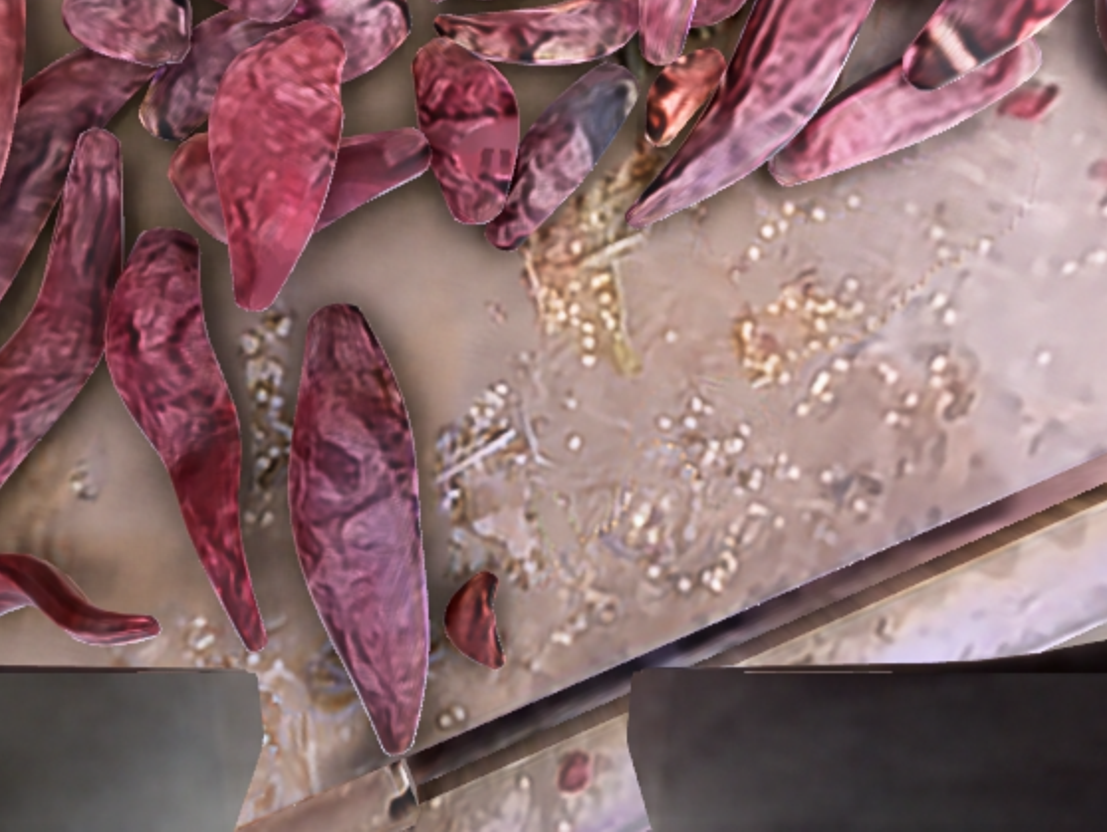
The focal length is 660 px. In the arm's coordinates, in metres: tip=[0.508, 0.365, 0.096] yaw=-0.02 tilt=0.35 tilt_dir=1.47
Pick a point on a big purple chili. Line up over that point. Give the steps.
Big purple chili: pixel (375, 519)
Going straight down, the gripper lands at: (441, 528)
Offset right in the image ≈ -0.018 m
Offset up in the image ≈ 0.007 m
Image right, in the arm's axes = (cos(yaw), sin(yaw)) = (cos(-0.02), sin(-0.02)) = (1.000, -0.020)
Image up, in the arm's axes = (-sin(yaw), cos(yaw)) = (0.020, 1.000)
Move = offset right · image right + offset up · image up = -0.018 · (1.000, -0.020) + 0.007 · (0.020, 1.000) = (-0.018, 0.007) m
New position = tip + move = (0.508, 0.365) + (-0.018, 0.007) = (0.490, 0.372) m
Distance to move = √((-0.018)² + 0.007²) = 0.019 m
Lined up already (within 0.02 m)? 0.019 < 0.02, so yes
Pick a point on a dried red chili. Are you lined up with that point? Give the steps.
Dried red chili: pixel (58, 318)
Going straight down, the gripper lands at: (441, 528)
Offset right in the image ≈ -0.112 m
Offset up in the image ≈ 0.063 m
Image right, in the arm's axes = (cos(yaw), sin(yaw)) = (cos(-0.02), sin(-0.02)) = (1.000, -0.020)
Image up, in the arm's axes = (-sin(yaw), cos(yaw)) = (0.020, 1.000)
Move = offset right · image right + offset up · image up = -0.112 · (1.000, -0.020) + 0.063 · (0.020, 1.000) = (-0.111, 0.065) m
New position = tip + move = (0.508, 0.365) + (-0.111, 0.065) = (0.397, 0.430) m
Distance to move = √((-0.111)² + 0.065²) = 0.129 m
Lined up (within 0.02 m)? 0.129 ≥ 0.02, so no
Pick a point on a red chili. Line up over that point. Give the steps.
Red chili: pixel (276, 151)
Going straight down, the gripper lands at: (441, 528)
Offset right in the image ≈ -0.044 m
Offset up in the image ≈ 0.105 m
Image right, in the arm's axes = (cos(yaw), sin(yaw)) = (cos(-0.02), sin(-0.02)) = (1.000, -0.020)
Image up, in the arm's axes = (-sin(yaw), cos(yaw)) = (0.020, 1.000)
Move = offset right · image right + offset up · image up = -0.044 · (1.000, -0.020) + 0.105 · (0.020, 1.000) = (-0.042, 0.106) m
New position = tip + move = (0.508, 0.365) + (-0.042, 0.106) = (0.466, 0.471) m
Distance to move = √((-0.042)² + 0.106²) = 0.114 m
Lined up already (within 0.02 m)? 0.114 ≥ 0.02, so no
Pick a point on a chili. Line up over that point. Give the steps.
Chili: pixel (766, 86)
Going straight down, the gripper lands at: (441, 528)
Offset right in the image ≈ 0.093 m
Offset up in the image ≈ 0.130 m
Image right, in the arm's axes = (cos(yaw), sin(yaw)) = (cos(-0.02), sin(-0.02)) = (1.000, -0.020)
Image up, in the arm's axes = (-sin(yaw), cos(yaw)) = (0.020, 1.000)
Move = offset right · image right + offset up · image up = 0.093 · (1.000, -0.020) + 0.130 · (0.020, 1.000) = (0.096, 0.128) m
New position = tip + move = (0.508, 0.365) + (0.096, 0.128) = (0.604, 0.493) m
Distance to move = √(0.096² + 0.128²) = 0.160 m
Lined up already (within 0.02 m)? 0.160 ≥ 0.02, so no
